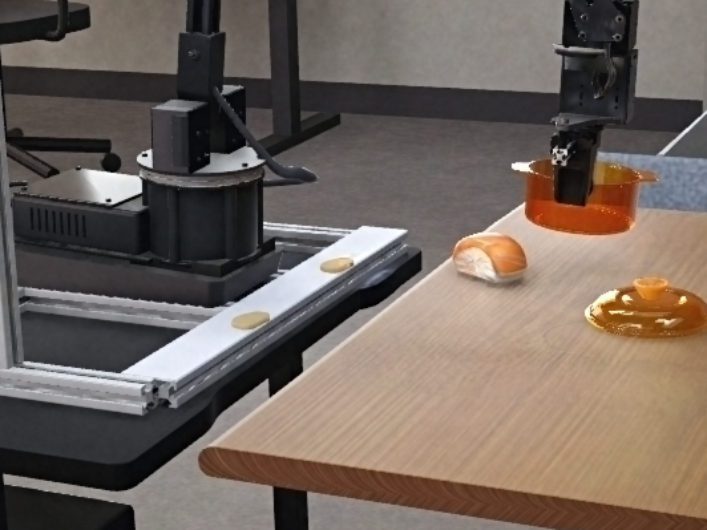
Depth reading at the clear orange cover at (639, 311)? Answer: approximately 1.11 m
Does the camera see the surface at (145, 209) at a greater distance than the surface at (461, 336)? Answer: yes
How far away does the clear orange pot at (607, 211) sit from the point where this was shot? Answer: approximately 1.20 m
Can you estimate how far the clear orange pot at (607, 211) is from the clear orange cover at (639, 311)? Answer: approximately 0.12 m
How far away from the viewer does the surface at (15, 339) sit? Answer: approximately 1.14 m
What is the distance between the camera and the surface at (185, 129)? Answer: approximately 1.23 m
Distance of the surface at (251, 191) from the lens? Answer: approximately 1.28 m
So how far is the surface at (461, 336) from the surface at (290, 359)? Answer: approximately 0.18 m
